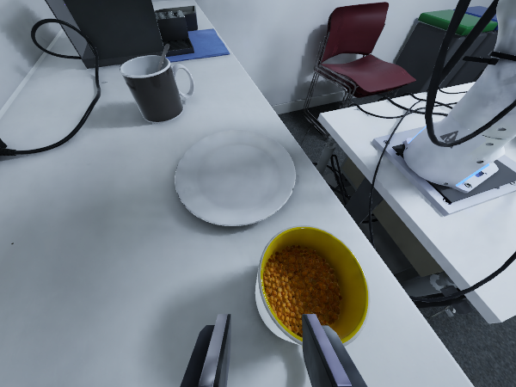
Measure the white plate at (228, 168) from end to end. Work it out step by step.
Real span ≈ 18.7 cm
Edge pixels: (174, 178), (295, 178)
Span in pixels = 295 - 174 = 121 px
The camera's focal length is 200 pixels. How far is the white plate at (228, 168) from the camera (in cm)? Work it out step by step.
Distance = focal length · real span / span in pixels = 200 · 18.7 / 121 = 30.9 cm
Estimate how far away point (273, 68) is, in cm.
156.3
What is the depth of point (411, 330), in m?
0.204
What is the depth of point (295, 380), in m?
0.181
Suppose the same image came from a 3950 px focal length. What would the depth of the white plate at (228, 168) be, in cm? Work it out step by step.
Distance = focal length · real span / span in pixels = 3950 · 18.7 / 121 = 610.5 cm
